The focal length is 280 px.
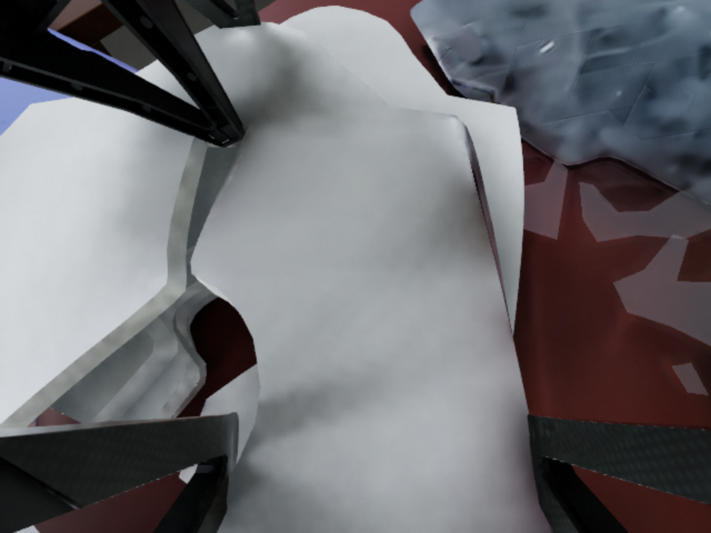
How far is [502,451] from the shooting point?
0.239 feet

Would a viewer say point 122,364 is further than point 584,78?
No

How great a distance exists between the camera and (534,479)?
70mm

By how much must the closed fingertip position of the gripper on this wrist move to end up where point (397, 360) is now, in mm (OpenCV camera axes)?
(6, -21, 4)

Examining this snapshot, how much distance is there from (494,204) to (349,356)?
96mm

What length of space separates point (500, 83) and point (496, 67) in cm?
1.0

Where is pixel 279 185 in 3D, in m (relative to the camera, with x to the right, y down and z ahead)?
(-0.029, -0.031, 0.107)

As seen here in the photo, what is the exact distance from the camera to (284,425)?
0.247ft

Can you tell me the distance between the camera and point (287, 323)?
3.39 inches

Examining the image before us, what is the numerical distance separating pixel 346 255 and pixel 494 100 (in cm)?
17.5

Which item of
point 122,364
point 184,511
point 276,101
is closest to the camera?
point 184,511

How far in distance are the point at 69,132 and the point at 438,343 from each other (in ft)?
0.564

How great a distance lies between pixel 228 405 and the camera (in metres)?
0.097

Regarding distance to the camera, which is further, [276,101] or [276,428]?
[276,101]

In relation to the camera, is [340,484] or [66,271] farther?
[66,271]

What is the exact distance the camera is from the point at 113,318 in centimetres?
8.7

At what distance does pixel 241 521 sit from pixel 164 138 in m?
0.137

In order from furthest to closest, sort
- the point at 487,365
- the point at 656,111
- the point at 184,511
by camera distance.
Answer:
the point at 656,111
the point at 487,365
the point at 184,511

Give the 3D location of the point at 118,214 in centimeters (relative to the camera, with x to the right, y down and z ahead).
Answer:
(-8.8, -1.9, 10.2)

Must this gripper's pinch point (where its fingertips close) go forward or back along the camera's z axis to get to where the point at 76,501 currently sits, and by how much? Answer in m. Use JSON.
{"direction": "back", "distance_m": 0.044}

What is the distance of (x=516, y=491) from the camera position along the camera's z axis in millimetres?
69

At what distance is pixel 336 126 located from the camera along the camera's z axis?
0.119 meters

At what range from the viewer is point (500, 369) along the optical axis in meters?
0.081

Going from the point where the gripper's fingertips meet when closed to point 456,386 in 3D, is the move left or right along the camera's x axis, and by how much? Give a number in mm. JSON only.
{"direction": "right", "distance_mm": 23}

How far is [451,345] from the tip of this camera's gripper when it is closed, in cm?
3.4

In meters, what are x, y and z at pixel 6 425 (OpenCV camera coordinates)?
(-0.098, 0.045, 0.077)

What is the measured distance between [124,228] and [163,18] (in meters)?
0.067
